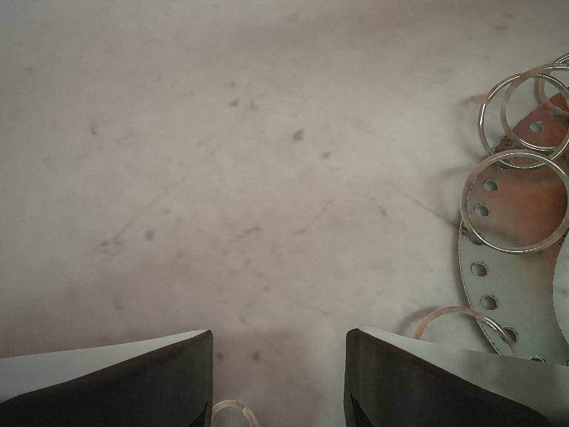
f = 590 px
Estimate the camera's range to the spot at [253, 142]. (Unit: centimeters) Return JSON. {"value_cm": 15.4}
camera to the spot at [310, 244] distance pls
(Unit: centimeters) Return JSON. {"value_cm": 13.9}
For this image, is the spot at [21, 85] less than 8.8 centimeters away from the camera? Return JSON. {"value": false}
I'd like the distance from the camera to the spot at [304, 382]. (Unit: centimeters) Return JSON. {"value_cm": 12.3}
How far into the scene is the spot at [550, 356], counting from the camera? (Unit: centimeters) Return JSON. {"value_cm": 12.3}
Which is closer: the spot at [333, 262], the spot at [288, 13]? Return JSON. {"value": "spot at [333, 262]"}
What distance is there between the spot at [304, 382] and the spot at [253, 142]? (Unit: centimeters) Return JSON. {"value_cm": 6.3}
